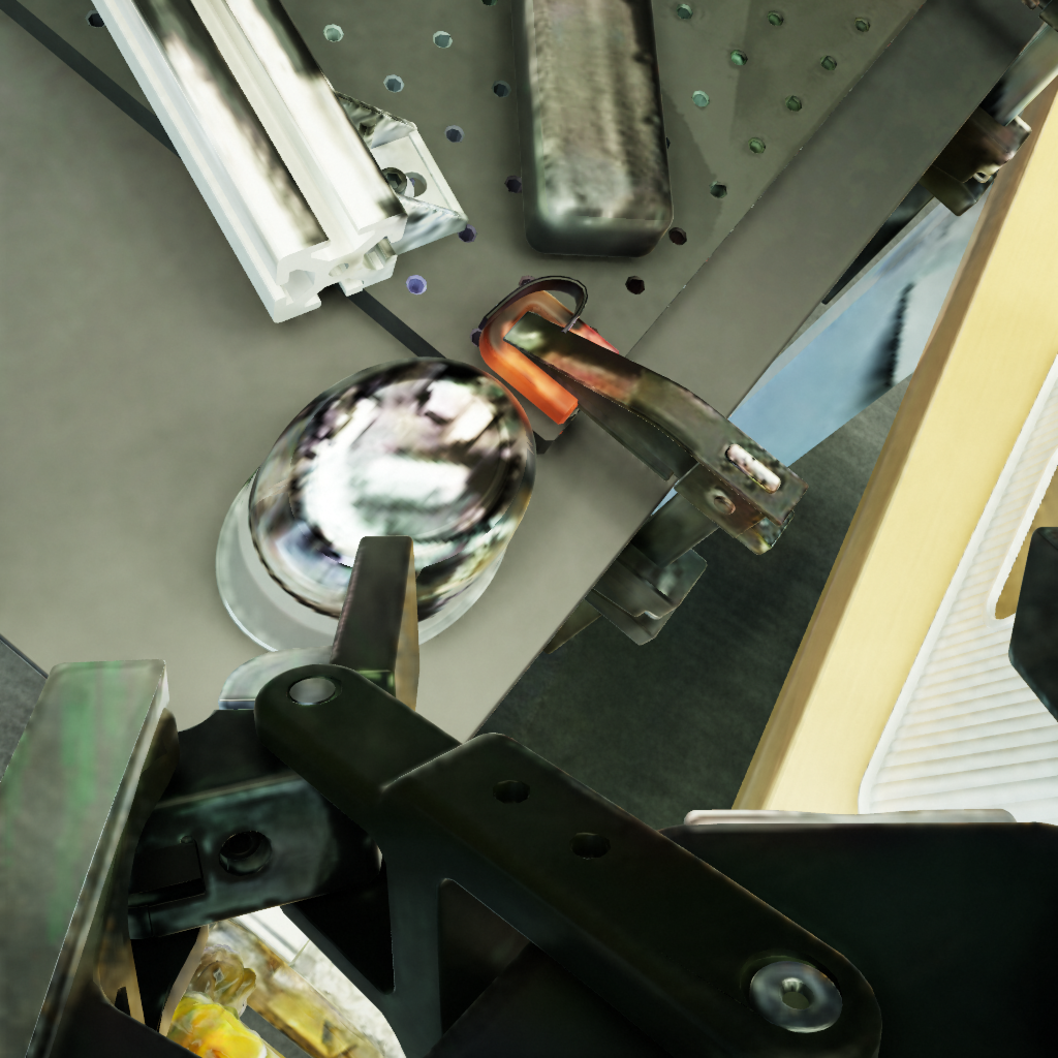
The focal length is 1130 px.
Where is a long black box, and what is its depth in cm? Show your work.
Location: (611, 142)
Endpoints: (518, 132), (664, 123)
Size in pixels = sqrt((664 - 518)^2 + (132 - 123)^2) = 146 px
True size ≈ 4.6 cm
Distance = focal length * true size / size in pixels = 1130 * 4.6 / 146 = 35.6 cm
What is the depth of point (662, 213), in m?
0.34
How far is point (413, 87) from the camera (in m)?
0.37
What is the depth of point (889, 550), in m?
0.49
